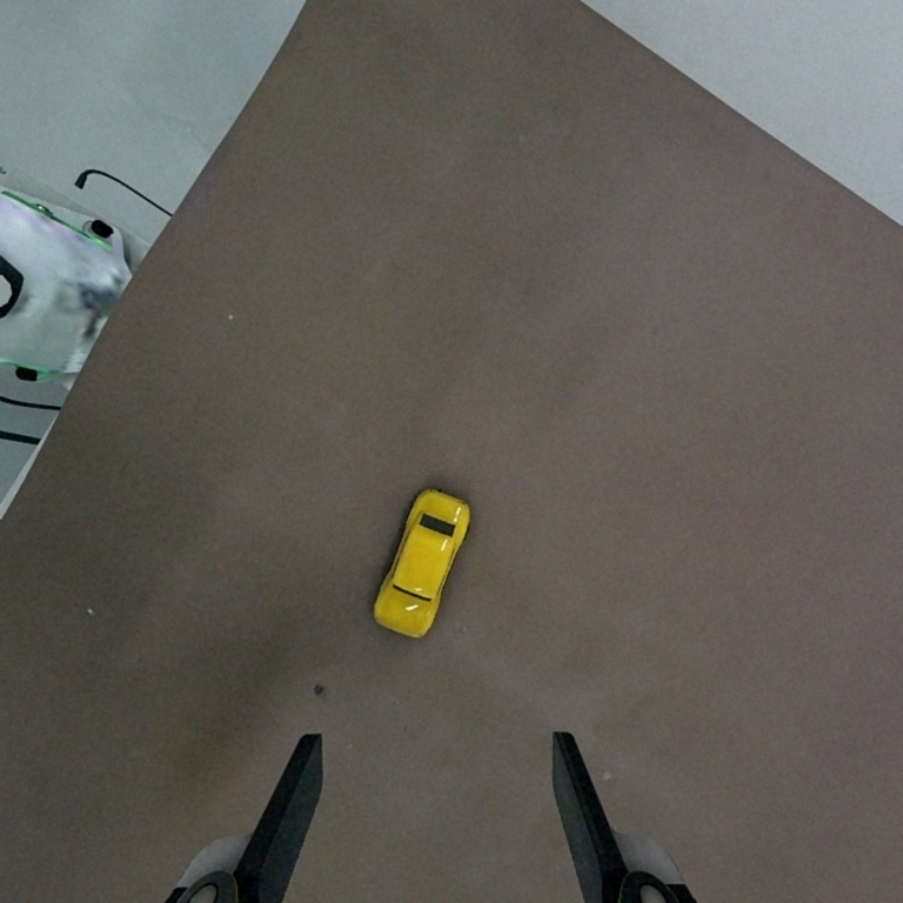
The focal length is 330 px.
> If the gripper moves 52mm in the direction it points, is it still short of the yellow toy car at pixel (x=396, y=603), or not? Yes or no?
Yes.
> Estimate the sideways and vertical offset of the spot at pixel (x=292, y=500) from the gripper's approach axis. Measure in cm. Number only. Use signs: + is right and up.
(-12.1, +5.9)
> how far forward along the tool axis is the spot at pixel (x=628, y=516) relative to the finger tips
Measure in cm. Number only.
13.6
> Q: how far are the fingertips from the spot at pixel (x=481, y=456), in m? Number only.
0.170
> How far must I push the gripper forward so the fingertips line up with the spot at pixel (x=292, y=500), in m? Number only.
0.141
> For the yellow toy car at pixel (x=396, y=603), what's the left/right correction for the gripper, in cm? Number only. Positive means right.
-3.4
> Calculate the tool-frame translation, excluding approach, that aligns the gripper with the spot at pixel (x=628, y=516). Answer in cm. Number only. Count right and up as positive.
(+14.3, +4.7)
